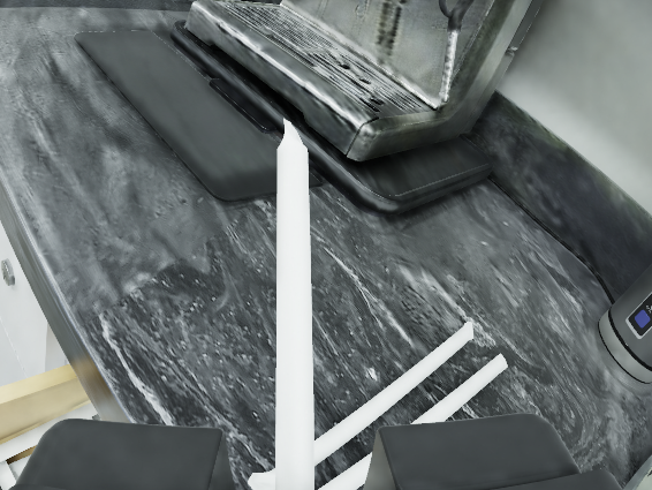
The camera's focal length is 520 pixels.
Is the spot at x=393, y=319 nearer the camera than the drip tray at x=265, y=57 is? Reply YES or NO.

YES

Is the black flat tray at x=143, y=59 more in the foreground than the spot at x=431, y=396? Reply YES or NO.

NO

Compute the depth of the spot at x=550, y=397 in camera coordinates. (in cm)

About 39.9 cm from the camera.

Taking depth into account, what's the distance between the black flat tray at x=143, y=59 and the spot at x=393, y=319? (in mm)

393 mm or so.

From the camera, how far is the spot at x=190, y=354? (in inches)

I'd say 11.3 in.

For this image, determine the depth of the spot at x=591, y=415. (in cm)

40.3 cm or so.

